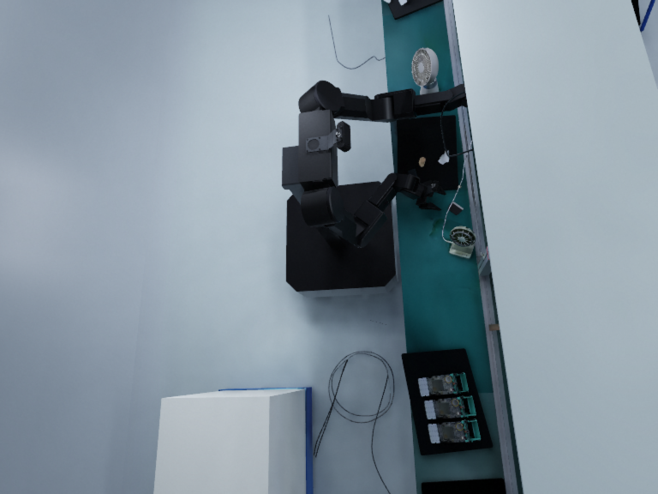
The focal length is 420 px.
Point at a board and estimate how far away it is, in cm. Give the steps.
Location: (439, 384)
Edges: (418, 389), (466, 382)
Span in pixels = sqrt((466 - 418)^2 + (389 - 382)^2) = 49 px
Real span: about 17.7 cm
Distance from the camera = focal length * real span / span in pixels = 420 * 17.7 / 49 = 151.7 cm
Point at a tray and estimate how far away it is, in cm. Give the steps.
Location: (439, 365)
Edges: (411, 407), (478, 394)
Span in pixels = sqrt((478 - 411)^2 + (407 - 394)^2) = 68 px
Real span: about 24.9 cm
Distance from the camera = focal length * real span / span in pixels = 420 * 24.9 / 68 = 153.8 cm
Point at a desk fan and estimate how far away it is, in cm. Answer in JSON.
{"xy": [430, 65], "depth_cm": 172.8}
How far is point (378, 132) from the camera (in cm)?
272.5
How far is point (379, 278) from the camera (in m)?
2.21
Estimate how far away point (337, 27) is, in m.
3.03
